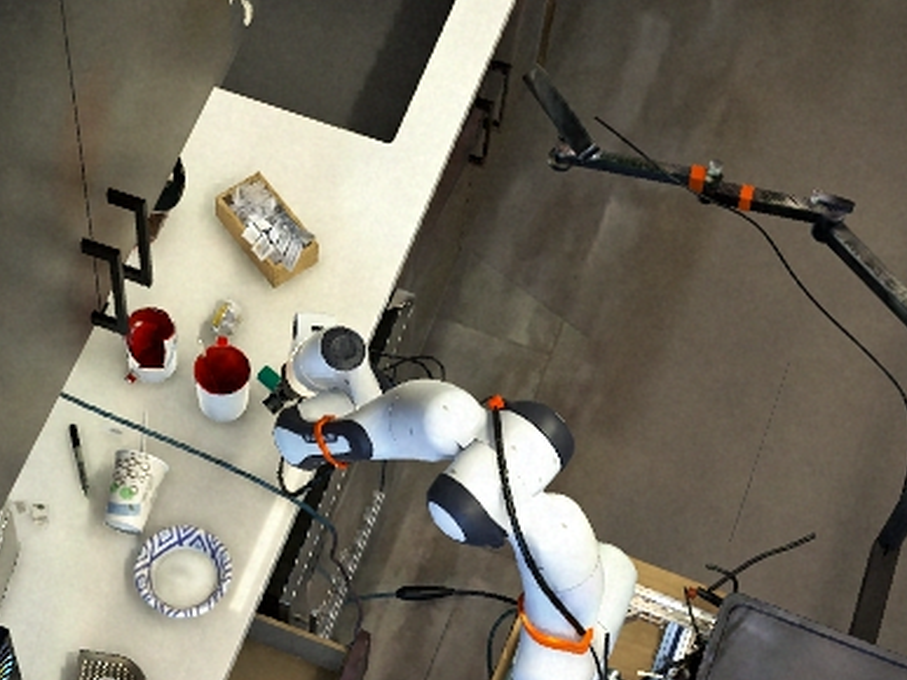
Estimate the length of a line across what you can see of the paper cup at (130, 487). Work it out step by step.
Real size: about 13.1 cm
Edges: (113, 529), (145, 453)
Size in pixels = sqrt((145 - 113)^2 + (529 - 453)^2) = 82 px
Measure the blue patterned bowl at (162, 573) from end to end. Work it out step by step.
Real size: about 14.9 cm
Edges: (150, 603), (216, 537)
Size in pixels = sqrt((216 - 150)^2 + (603 - 537)^2) = 93 px
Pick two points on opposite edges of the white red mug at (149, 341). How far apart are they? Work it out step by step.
Real size: about 12.3 cm
Edges: (148, 307), (152, 381)
Size in pixels = sqrt((152 - 148)^2 + (381 - 307)^2) = 74 px
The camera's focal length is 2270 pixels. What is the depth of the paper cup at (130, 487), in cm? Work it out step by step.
Distance = focal length * real size / size in pixels = 2270 * 13.1 / 82 = 362.6 cm
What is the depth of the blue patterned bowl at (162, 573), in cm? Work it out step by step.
Distance = focal length * real size / size in pixels = 2270 * 14.9 / 93 = 363.7 cm
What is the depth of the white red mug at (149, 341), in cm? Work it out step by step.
Distance = focal length * real size / size in pixels = 2270 * 12.3 / 74 = 377.3 cm
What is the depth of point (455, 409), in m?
3.016
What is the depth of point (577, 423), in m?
4.610
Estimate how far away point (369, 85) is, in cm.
428.8
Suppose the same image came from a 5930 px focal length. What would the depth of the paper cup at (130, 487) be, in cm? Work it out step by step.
Distance = focal length * real size / size in pixels = 5930 * 13.1 / 82 = 947.4 cm
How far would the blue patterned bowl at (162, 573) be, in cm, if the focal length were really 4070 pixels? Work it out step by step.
Distance = focal length * real size / size in pixels = 4070 * 14.9 / 93 = 652.1 cm
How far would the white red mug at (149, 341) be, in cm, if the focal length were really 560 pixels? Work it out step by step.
Distance = focal length * real size / size in pixels = 560 * 12.3 / 74 = 93.1 cm
